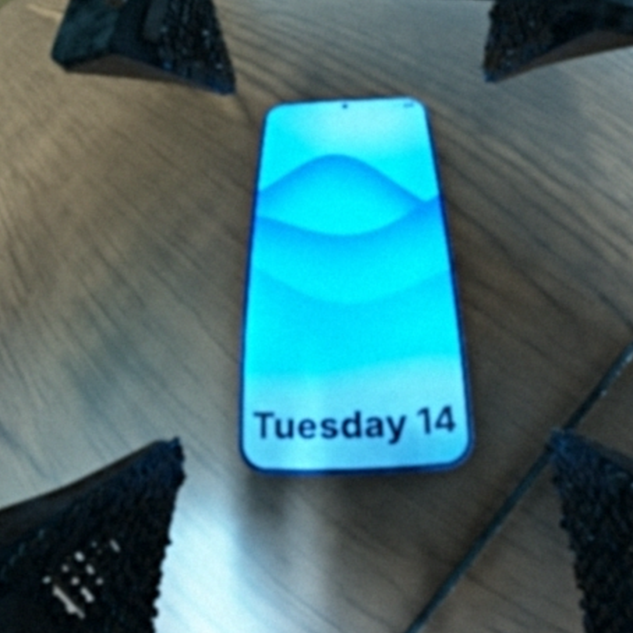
The phone near (359, 402) — depth in centimeters?

13.2 cm

How far is the black charging cable near (530, 476) from me, looking through this camera in centimeters?

11.0 cm

What's the as-the-crow-flies distance from the black charging cable near (530, 476) to the phone near (359, 402) in centimeters?

5.9 cm

